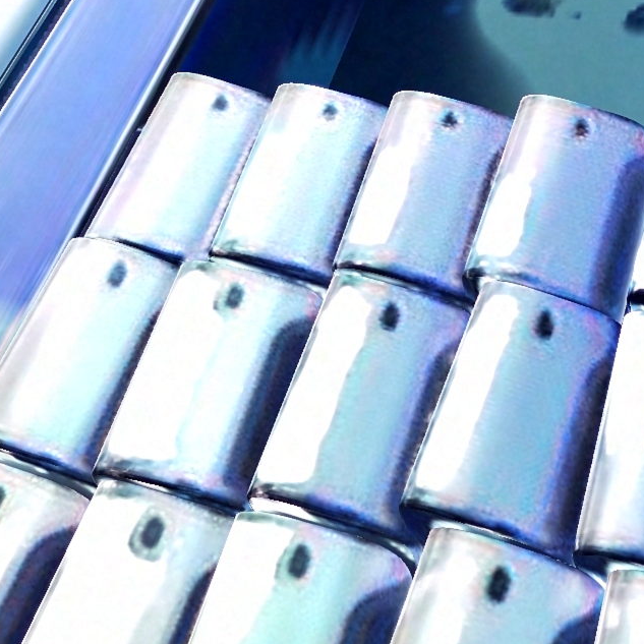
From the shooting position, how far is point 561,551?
298mm

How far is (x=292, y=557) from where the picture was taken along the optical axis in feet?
0.984

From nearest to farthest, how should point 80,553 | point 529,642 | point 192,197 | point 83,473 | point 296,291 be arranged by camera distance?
point 529,642 → point 80,553 → point 83,473 → point 296,291 → point 192,197

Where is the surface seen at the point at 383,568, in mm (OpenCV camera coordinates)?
(13, 52, 301)

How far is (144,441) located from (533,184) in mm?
116

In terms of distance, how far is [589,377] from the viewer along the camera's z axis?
32.2 centimetres

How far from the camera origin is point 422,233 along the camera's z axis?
0.355 metres

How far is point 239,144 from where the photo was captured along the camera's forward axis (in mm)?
392

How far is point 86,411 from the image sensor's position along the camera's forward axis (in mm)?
339

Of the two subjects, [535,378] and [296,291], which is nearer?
[535,378]

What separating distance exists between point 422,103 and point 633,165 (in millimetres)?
59

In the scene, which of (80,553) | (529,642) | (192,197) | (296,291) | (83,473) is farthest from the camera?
(192,197)

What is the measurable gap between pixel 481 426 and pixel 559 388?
0.84 inches

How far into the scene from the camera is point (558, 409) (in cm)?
31.6

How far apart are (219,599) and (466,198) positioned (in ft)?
0.414

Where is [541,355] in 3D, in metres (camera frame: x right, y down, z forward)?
(0.050, 0.008, 0.324)

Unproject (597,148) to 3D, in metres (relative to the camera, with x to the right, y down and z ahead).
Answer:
(0.071, -0.045, 0.365)

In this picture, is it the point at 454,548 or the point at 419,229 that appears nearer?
the point at 454,548

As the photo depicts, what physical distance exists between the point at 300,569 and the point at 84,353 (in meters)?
0.086

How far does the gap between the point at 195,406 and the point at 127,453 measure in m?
0.020

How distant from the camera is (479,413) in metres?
0.314

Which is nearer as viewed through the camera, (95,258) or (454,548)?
(454,548)

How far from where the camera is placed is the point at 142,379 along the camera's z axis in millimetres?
337
